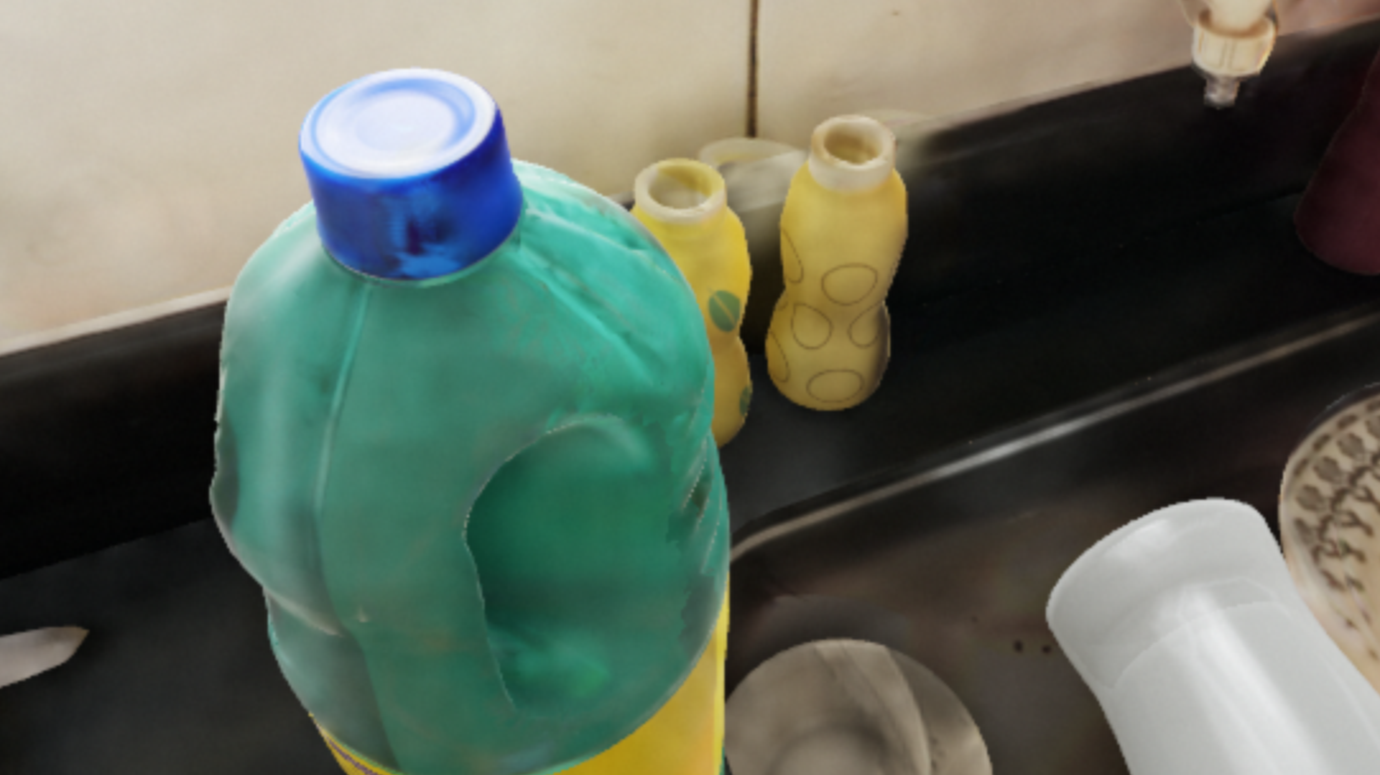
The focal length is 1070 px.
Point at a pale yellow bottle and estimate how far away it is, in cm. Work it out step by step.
Location: (845, 289)
Opposite edges: (783, 255), (895, 269)
Size in pixels = √((895 - 783)² + (269 - 255)²) = 113 px
Physical size ≈ 4.7 cm
Distance = focal length × physical size / size in pixels = 1070 × 4.7 / 113 = 44.5 cm
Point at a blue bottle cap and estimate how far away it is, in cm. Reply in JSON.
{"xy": [414, 197], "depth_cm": 16.6}
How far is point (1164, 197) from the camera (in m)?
0.572
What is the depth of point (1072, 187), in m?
0.532
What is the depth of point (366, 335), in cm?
17.6
